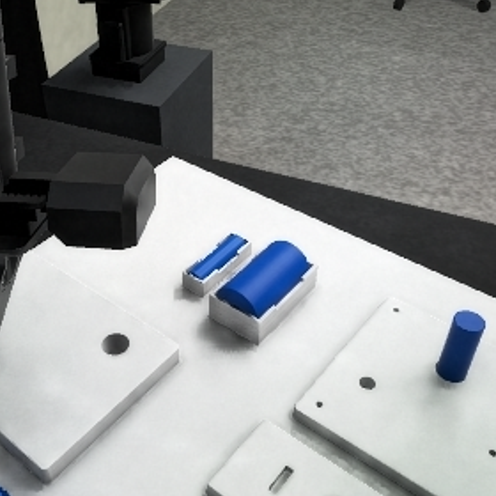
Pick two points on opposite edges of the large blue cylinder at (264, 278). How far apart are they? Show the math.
Real size ≈ 3.1 cm
Edge pixels: (248, 262), (283, 297)
Apparent size = √((283 - 248)² + (297 - 262)²) = 49 px
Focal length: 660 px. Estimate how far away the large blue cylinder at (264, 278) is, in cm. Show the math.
Distance from the camera = focal length × real size / apparent size = 660 × 3.1 / 49 = 41.8 cm
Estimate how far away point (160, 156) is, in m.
0.580
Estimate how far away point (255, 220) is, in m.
0.496
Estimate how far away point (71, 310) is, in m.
0.412
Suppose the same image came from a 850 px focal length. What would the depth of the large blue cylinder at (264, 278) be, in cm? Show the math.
Distance from the camera = focal length × real size / apparent size = 850 × 3.1 / 49 = 53.8 cm
